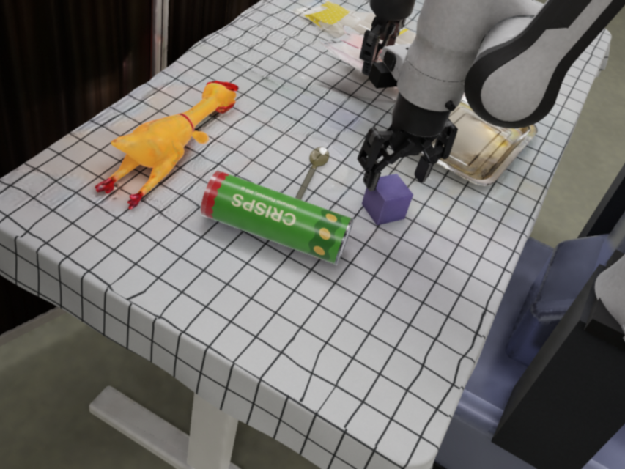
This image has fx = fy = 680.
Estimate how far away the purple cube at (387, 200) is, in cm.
104.2
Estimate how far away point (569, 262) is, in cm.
134.0
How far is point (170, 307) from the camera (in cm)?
86.7
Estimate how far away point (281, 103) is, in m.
1.23
